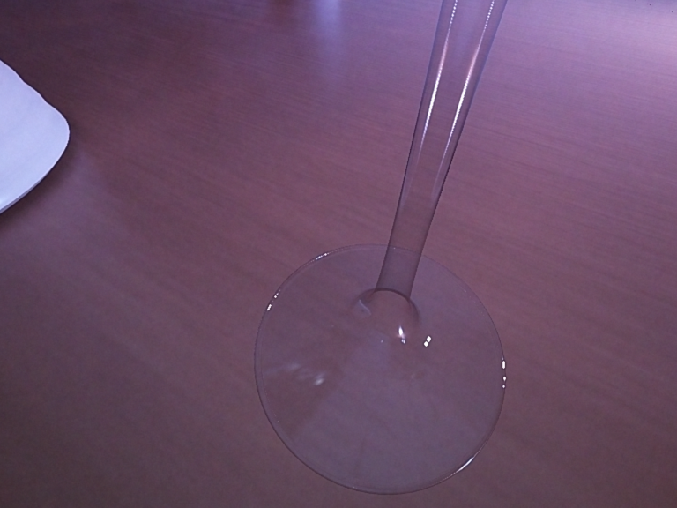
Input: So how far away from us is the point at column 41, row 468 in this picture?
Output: Maybe 0.071 metres.
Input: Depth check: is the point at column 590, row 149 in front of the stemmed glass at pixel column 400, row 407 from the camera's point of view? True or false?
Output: False.
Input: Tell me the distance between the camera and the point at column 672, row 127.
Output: I'd say 0.185 metres.
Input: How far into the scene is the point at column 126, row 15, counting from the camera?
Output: I'd estimate 0.325 metres.
